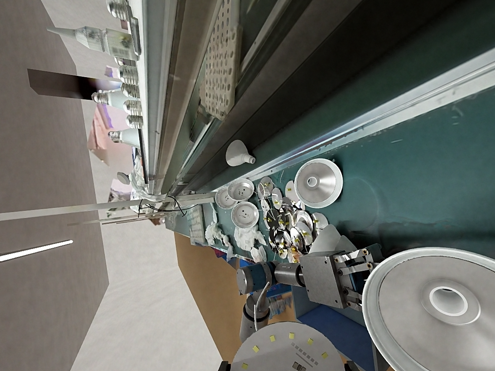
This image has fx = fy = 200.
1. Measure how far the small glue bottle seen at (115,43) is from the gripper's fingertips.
Approximately 13.5 in
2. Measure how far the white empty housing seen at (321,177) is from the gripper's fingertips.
Approximately 17.2 in
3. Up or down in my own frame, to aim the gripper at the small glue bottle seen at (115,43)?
Up
